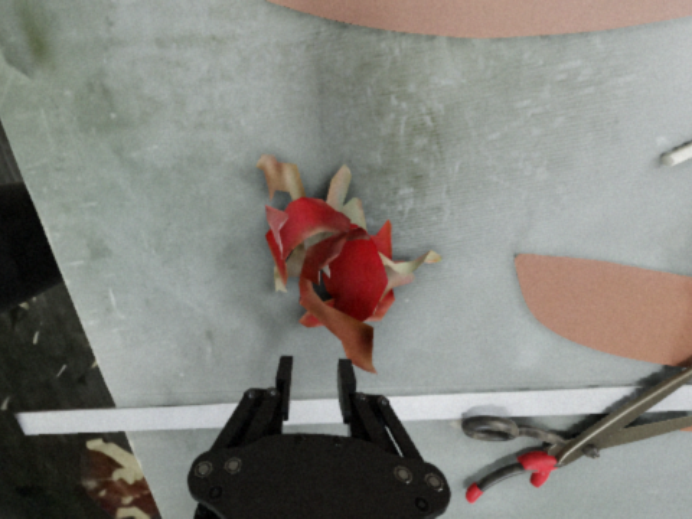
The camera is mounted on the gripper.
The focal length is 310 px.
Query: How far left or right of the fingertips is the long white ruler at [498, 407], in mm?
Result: 156 millimetres right
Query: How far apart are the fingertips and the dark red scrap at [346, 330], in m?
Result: 0.037 metres
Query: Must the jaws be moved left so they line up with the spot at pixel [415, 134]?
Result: nope
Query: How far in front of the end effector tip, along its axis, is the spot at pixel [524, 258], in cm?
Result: 6.6 centimetres
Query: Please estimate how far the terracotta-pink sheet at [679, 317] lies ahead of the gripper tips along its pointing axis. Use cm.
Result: 6.5 centimetres
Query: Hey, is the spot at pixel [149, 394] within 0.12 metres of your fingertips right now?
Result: nope
